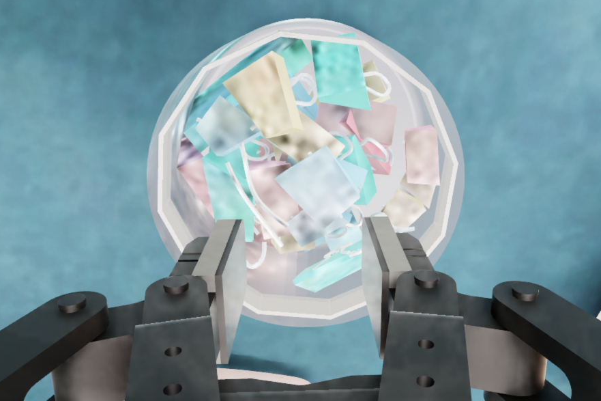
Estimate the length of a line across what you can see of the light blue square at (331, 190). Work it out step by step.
True span: about 1.9 cm
Opposite edges: (304, 211), (349, 177)
Span in the image = sqrt((349 - 304)^2 + (211 - 177)^2) = 56 px
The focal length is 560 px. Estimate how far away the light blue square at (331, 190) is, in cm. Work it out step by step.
Distance = focal length * true span / span in the image = 560 * 1.9 / 56 = 19.0 cm
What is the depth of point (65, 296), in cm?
10.7
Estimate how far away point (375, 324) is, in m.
0.135
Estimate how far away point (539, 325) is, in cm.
9.9
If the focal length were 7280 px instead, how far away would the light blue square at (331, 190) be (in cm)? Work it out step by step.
Distance = focal length * true span / span in the image = 7280 * 1.9 / 56 = 247.0 cm
